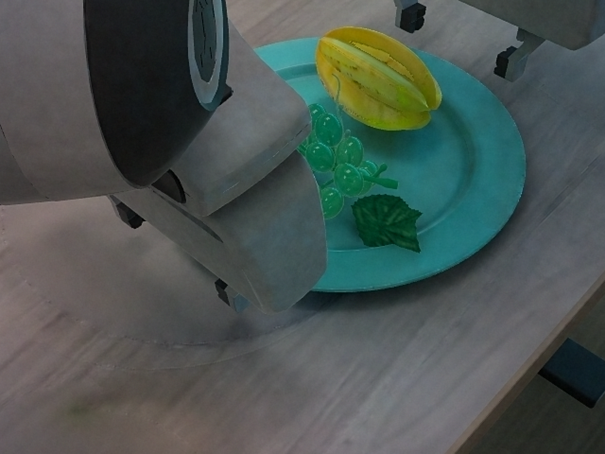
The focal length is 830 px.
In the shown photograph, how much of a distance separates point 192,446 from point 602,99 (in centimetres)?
38.6

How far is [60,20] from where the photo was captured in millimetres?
203

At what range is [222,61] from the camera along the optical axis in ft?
0.894

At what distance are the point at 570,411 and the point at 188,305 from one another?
95.1 centimetres

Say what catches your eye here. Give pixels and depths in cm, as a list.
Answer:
- yellow star fruit [371, 76]: 52.1 cm
- green grapes [346, 165]: 47.2 cm

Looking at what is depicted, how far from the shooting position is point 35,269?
0.496 meters

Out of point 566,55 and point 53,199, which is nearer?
point 53,199

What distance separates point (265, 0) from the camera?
0.692 metres

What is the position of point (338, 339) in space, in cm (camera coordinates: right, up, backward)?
(2.0, -6.2, -45.8)

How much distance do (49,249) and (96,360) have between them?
0.092 metres

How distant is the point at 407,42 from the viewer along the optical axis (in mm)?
649

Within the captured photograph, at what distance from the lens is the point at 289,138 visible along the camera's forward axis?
1.096 feet

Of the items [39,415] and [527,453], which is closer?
[39,415]

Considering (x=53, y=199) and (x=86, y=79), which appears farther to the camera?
(x=53, y=199)

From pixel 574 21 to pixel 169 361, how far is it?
31.7 centimetres

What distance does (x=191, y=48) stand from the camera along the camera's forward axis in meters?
0.233

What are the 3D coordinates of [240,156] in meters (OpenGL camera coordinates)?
(-0.024, 0.027, -0.321)

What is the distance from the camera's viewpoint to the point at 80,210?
52.8 cm
